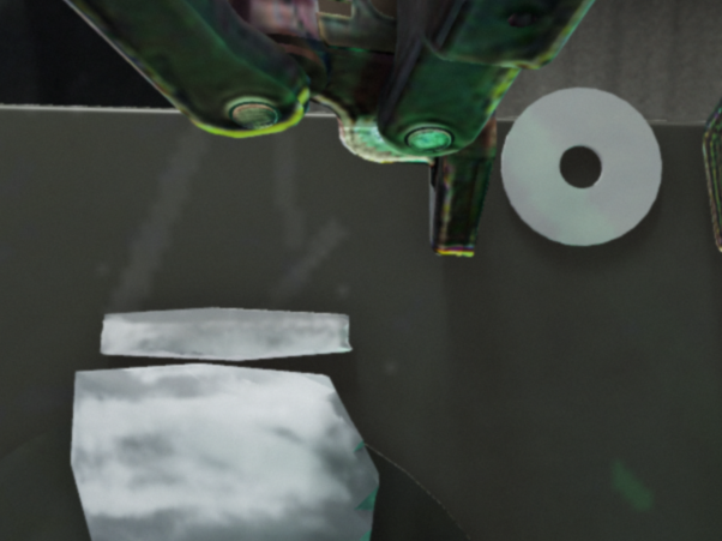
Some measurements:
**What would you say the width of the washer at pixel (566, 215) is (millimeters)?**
I'd estimate 25 mm.

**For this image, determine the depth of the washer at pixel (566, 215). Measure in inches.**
Roughly 6.8 in.

